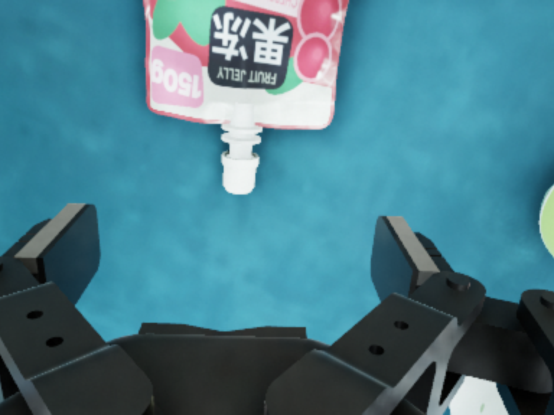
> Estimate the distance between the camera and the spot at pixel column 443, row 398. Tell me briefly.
The depth is 10.2 centimetres.
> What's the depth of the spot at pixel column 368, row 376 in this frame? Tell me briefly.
Maybe 6.9 centimetres.
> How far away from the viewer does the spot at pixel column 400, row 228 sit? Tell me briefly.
I'd estimate 13.7 centimetres.
